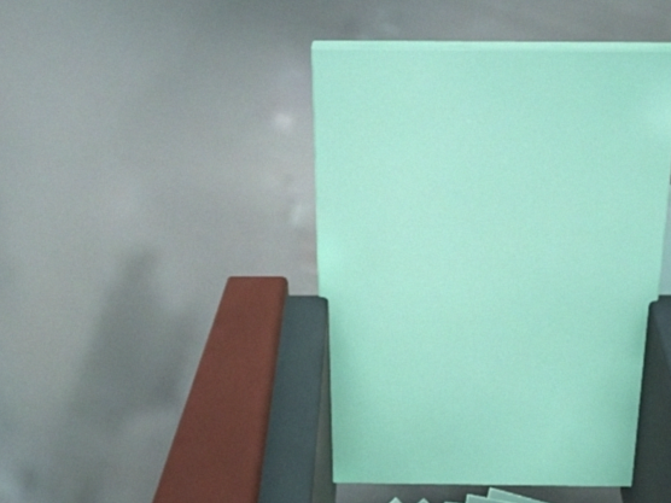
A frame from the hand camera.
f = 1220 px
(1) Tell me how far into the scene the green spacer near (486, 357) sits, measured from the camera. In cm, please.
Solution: 8.7 cm
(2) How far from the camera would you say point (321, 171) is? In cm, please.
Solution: 8.2 cm
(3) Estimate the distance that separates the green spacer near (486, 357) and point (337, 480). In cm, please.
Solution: 1.5 cm
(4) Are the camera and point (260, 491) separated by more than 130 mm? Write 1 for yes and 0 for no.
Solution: 0
